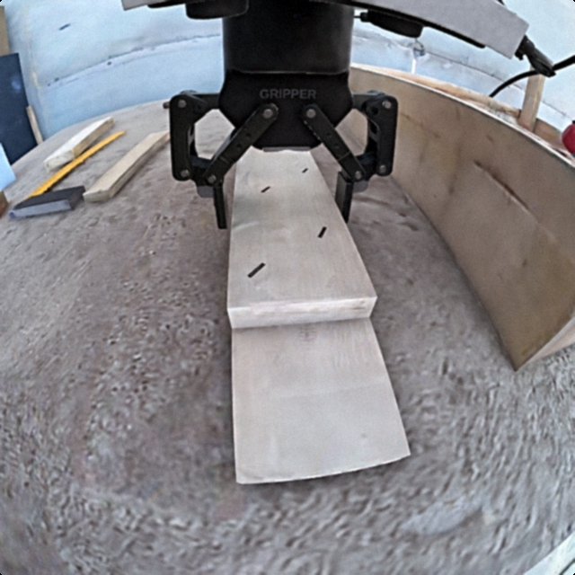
I want the one farther from the camera, the narrow pale wooden strip at (110, 186) or the point at (288, 254).
A: the point at (288, 254)
B: the narrow pale wooden strip at (110, 186)
=> B
Quick one: the pale wooden board at (71, 145) or the point at (164, 207), which is farther out from the camera?
A: the point at (164, 207)
B: the pale wooden board at (71, 145)
=> B
I wonder if the point at (31, 456) is further away from the camera than the point at (401, 234).
A: Yes
B: No
=> B
closer to camera: the point at (428, 101) or the point at (379, 397)?
A: the point at (379, 397)
B: the point at (428, 101)
=> A
How far would I have to move to get from the pale wooden board at (71, 145) to the point at (379, 397) in a straight line?
A: 17.6 cm
B: 131.6 cm
C: 34.4 cm
D: 67.3 cm
=> D
Estimate depth: the point at (335, 392).
A: 12.2 cm
B: 20.9 cm
C: 36.0 cm
=> A
I need the actual distance from the point at (335, 392) to the narrow pale wooden strip at (110, 186), not the on-screen one.
A: 33.1 cm
B: 132.0 cm
C: 263.8 cm
D: 66.1 cm
=> A
